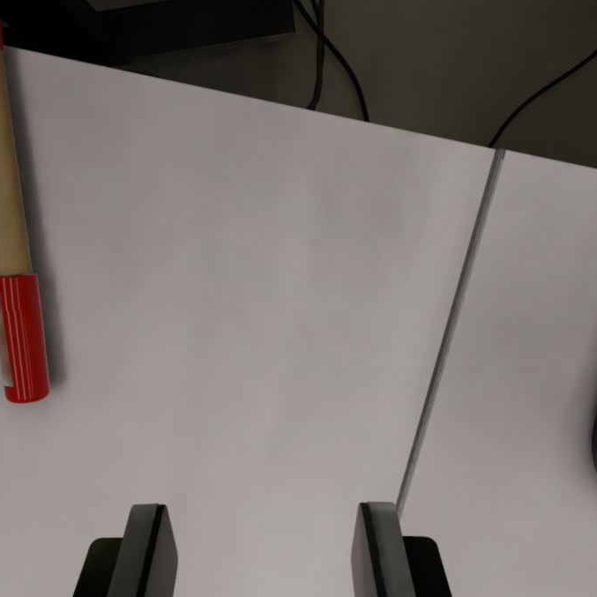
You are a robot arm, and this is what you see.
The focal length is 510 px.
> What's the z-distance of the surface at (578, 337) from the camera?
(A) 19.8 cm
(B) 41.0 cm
(A)
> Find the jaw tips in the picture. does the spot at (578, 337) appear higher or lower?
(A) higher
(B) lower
(A)
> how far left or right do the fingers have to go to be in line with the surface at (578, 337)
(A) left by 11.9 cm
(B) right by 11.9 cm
(B)
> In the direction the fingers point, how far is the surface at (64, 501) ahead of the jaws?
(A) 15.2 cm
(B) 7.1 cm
(B)
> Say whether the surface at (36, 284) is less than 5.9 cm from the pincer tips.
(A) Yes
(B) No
(B)
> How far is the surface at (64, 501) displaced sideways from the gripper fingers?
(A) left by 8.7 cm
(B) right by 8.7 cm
(A)
